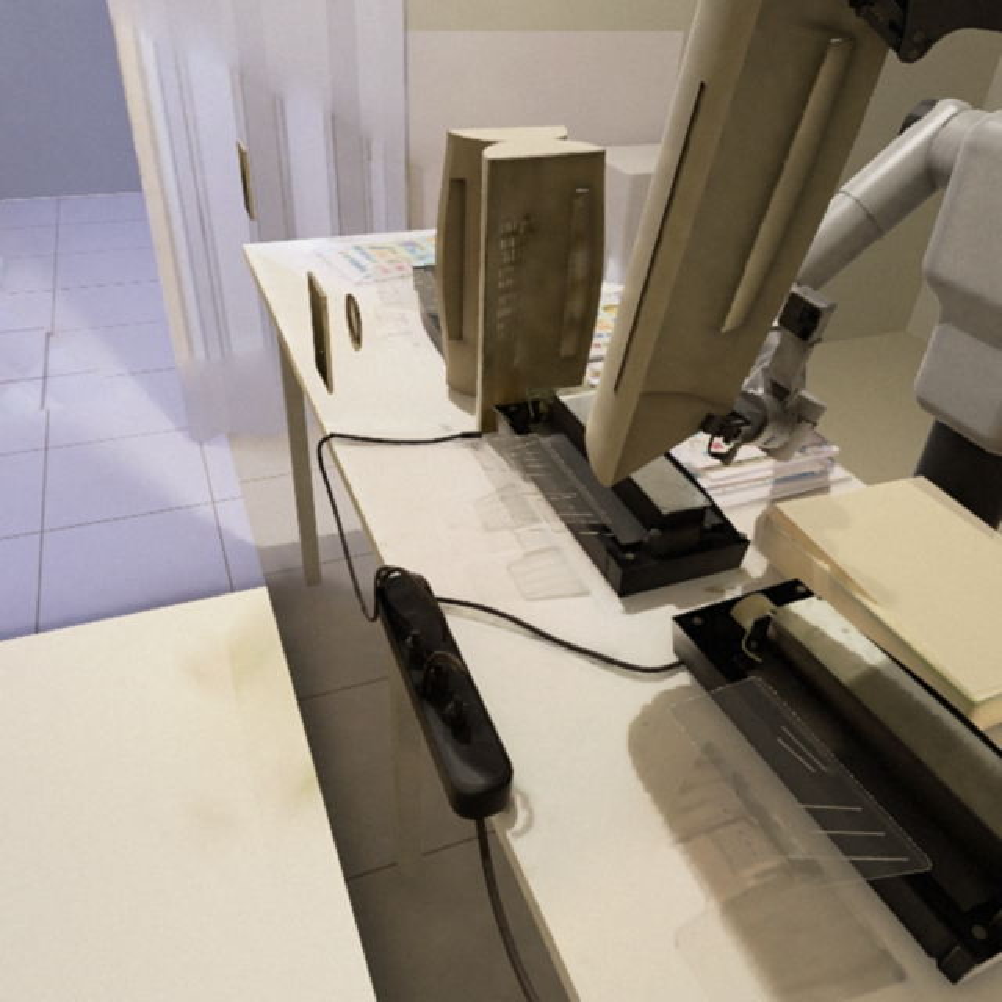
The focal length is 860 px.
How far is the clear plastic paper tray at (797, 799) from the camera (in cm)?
63.9
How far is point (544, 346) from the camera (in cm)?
125.1
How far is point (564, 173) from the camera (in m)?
1.109
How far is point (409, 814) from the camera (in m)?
1.483
